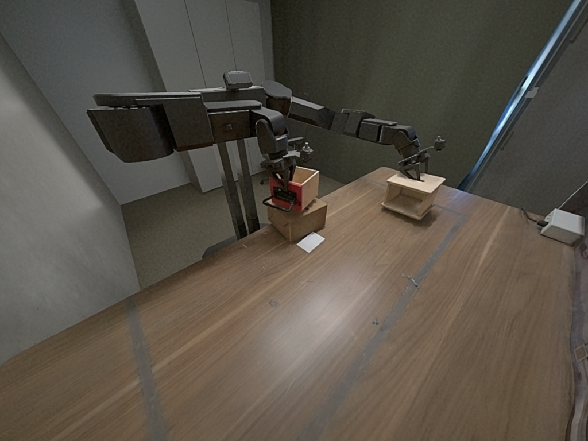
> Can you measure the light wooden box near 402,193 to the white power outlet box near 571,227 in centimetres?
About 48.7cm.
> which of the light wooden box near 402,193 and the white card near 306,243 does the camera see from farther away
The light wooden box.
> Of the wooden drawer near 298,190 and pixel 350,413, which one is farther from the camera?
The wooden drawer near 298,190.
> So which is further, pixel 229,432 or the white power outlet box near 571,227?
The white power outlet box near 571,227.
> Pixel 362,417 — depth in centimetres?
About 31.7cm.
